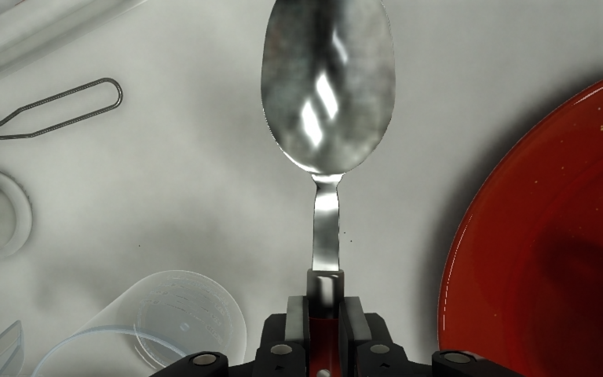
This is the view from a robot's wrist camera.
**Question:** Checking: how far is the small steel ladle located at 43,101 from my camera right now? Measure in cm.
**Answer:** That's 27.0 centimetres.

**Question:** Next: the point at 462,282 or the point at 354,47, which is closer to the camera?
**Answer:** Closer: the point at 354,47

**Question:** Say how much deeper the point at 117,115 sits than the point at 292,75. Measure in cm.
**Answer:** 11.4 centimetres farther.

